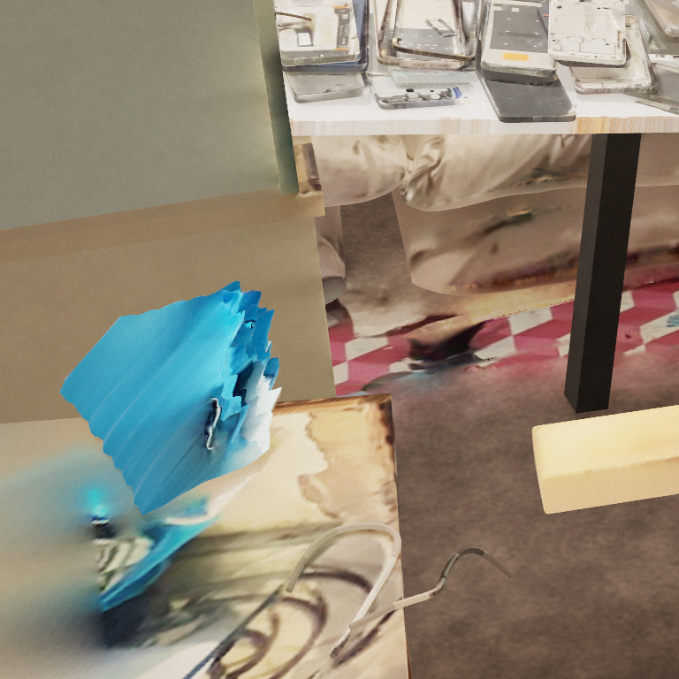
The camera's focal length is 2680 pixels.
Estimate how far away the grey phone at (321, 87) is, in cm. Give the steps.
Real size ≈ 7.5 cm
Edges: (288, 87), (369, 87)
Size in the image = 369 - 288 = 81 px
Distance = focal length * real size / size in the image = 2680 * 7.5 / 81 = 248.1 cm
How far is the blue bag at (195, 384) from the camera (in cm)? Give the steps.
Real size ≈ 15.3 cm
Edges: (93, 434), (270, 349)
Size in the image = sqrt((270 - 93)^2 + (434 - 349)^2) = 196 px
Distance = focal length * real size / size in the image = 2680 * 15.3 / 196 = 209.2 cm
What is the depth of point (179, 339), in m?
2.093
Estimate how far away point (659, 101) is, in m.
2.468
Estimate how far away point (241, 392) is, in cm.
204.7
